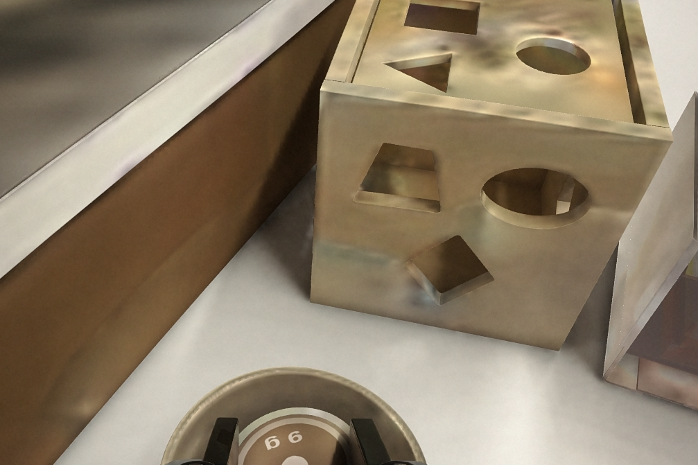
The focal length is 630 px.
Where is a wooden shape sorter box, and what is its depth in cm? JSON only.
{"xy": [464, 238], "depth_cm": 30.7}
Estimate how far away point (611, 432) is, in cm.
31.4
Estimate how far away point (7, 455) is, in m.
0.267
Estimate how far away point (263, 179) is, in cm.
39.1
